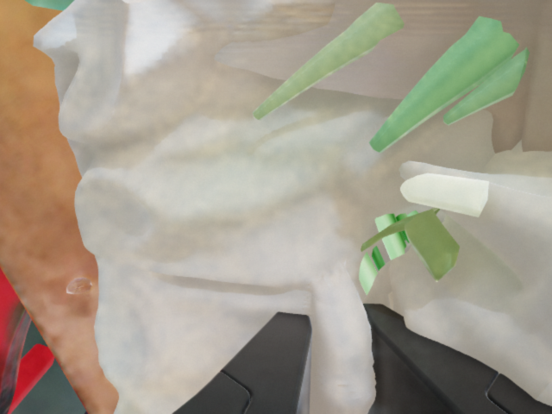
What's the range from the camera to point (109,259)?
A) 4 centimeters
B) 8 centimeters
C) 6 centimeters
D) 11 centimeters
D)

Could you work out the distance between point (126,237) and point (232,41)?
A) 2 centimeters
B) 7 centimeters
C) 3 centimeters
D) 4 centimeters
D)

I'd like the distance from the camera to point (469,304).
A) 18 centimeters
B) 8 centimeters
B)

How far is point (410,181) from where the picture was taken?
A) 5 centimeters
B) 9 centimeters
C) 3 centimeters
B)

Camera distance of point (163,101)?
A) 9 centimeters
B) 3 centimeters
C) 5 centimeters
A)

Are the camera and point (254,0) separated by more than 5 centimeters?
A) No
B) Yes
B)

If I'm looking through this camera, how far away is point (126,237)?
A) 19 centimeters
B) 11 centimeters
B)

